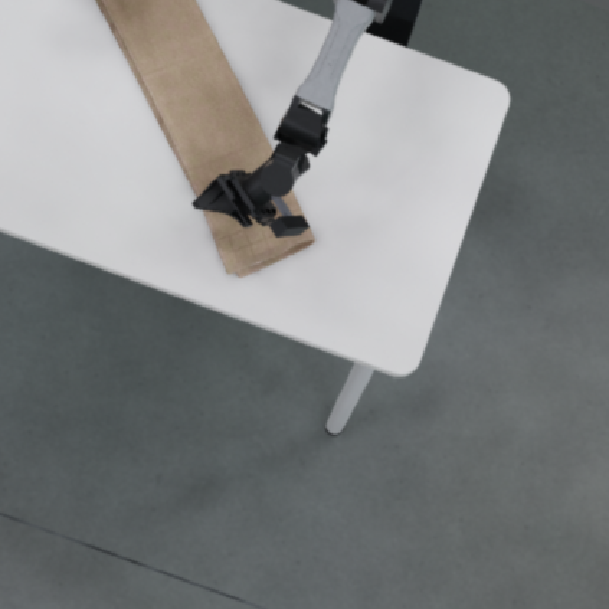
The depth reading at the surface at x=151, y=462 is 10.4 feet.
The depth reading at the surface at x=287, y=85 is 8.5 feet.
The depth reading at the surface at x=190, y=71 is 8.5 feet.
